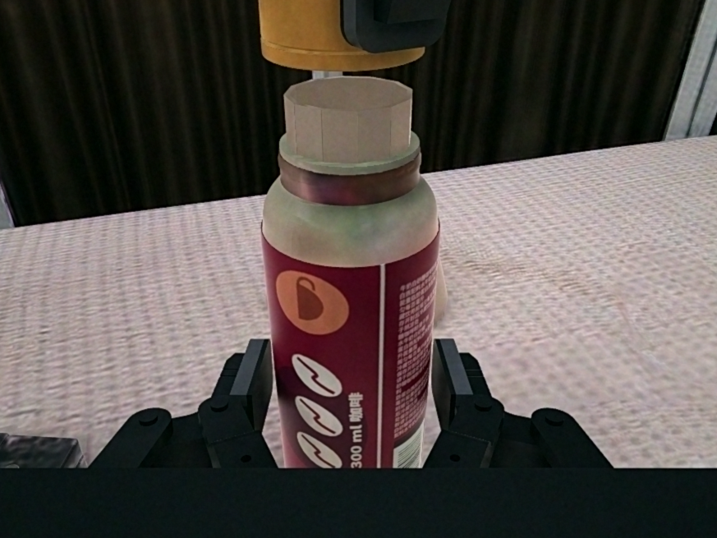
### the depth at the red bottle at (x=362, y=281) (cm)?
15.3 centimetres

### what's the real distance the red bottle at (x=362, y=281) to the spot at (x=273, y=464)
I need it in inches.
2.0 inches

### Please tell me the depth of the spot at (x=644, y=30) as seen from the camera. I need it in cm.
63.4 centimetres

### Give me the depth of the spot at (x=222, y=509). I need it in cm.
4.3 centimetres

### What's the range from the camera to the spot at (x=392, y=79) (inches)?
34.0 inches

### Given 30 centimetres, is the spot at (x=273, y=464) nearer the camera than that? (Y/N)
Y

